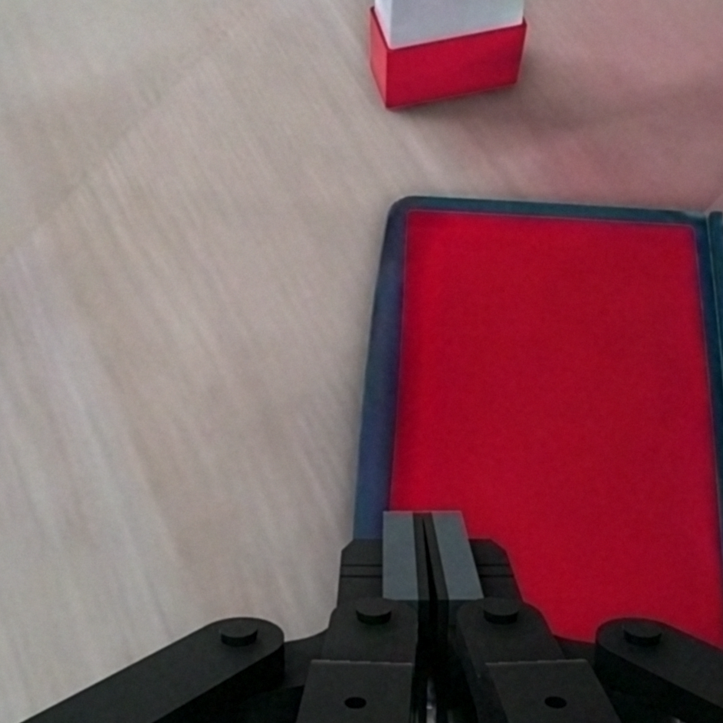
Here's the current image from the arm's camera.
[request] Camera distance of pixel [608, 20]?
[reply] 0.323 m
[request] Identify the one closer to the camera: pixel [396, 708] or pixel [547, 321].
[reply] pixel [396, 708]
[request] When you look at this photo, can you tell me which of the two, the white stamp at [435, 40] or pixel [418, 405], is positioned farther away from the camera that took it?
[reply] the white stamp at [435, 40]
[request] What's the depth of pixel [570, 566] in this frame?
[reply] 0.231 m
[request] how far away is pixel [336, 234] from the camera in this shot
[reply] 0.285 m
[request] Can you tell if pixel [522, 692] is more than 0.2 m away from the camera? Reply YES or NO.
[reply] NO
